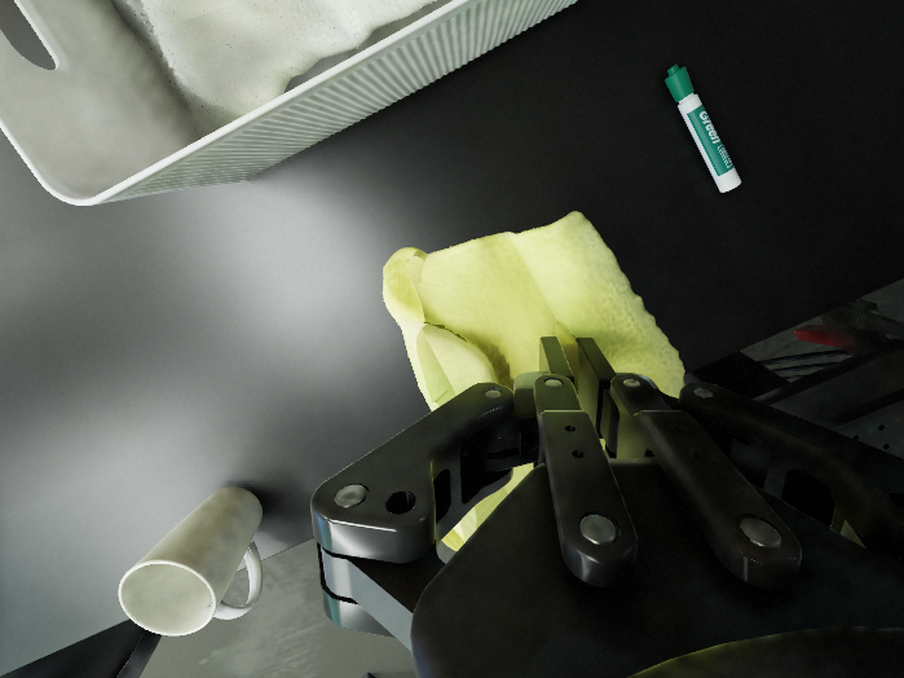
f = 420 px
left/right + up/down from the tool axis to the white cup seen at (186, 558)
left: 294 mm, then down: 251 mm
left/right + up/down from the tool axis to the green marker pen seen at (695, 106)
right: 151 mm, then up: 129 mm
How deep is the white cup relative to the fingertips, in the gripper's pointing direction?
141 mm
I need the approach-axis distance from the fingertips to the green marker pen seen at (695, 106).
241 mm
